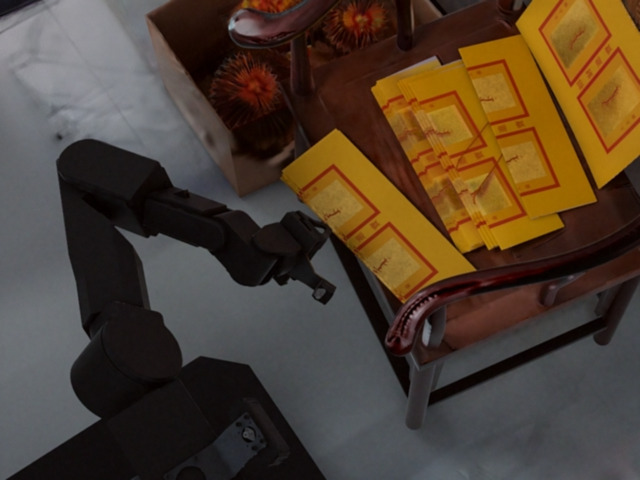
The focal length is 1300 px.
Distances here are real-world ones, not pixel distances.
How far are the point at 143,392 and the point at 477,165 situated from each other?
2.361 ft

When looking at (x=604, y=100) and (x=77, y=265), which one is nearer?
(x=77, y=265)

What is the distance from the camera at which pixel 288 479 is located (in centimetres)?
218.8

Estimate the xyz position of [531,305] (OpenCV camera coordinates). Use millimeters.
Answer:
(337, 104, 2071)

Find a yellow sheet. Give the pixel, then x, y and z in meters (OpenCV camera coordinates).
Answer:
[336, 187], at (0.027, -0.087, 2.129)

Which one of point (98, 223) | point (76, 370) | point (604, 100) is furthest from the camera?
point (604, 100)

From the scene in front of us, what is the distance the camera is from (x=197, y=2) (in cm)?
255.0

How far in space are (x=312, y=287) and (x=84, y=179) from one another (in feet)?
1.245

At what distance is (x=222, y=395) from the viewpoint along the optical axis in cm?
224.5

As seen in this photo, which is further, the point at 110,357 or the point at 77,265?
the point at 77,265

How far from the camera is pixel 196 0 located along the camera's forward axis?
100.18 inches

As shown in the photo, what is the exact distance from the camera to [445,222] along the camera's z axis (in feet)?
6.956

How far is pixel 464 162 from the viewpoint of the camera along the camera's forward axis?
7.010ft

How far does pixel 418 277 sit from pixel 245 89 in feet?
1.844

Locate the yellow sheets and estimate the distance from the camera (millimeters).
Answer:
(505, 226), 2094 millimeters

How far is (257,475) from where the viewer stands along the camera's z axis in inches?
86.26

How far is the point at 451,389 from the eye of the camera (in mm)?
2374

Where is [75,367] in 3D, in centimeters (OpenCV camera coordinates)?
(-33.5, 17.4, 178.1)

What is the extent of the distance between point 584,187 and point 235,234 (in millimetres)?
626
